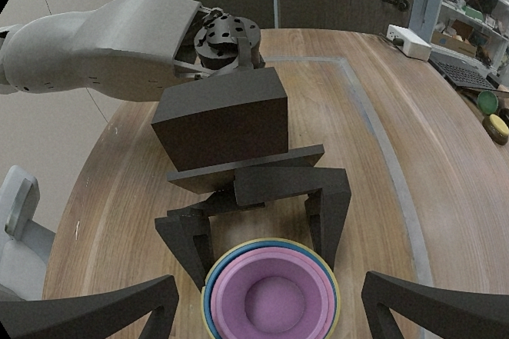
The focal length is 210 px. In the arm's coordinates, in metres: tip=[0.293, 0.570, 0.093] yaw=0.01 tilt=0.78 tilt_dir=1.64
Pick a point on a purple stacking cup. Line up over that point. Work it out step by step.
Purple stacking cup: at (256, 307)
Going straight down, the gripper lands at: (275, 297)
Offset right in the image ≈ -0.013 m
Offset up in the image ≈ -0.009 m
Image right, in the arm's axes = (cos(yaw), sin(yaw)) = (cos(0.01), sin(0.01)) = (1.000, 0.010)
Image up, in the arm's axes = (-sin(yaw), cos(yaw)) = (-0.010, 1.000)
Move = offset right × image right + offset up × image up = -0.013 × (1.000, 0.010) + (-0.009) × (-0.010, 1.000) = (-0.013, -0.009) m
Target = tip + move = (0.293, 0.570) + (-0.013, -0.009) = (0.280, 0.561) m
Length of the move = √((-0.013)² + (-0.009)²) = 0.016 m
Lined up before moving (within 0.02 m)? 0.016 < 0.02, so yes
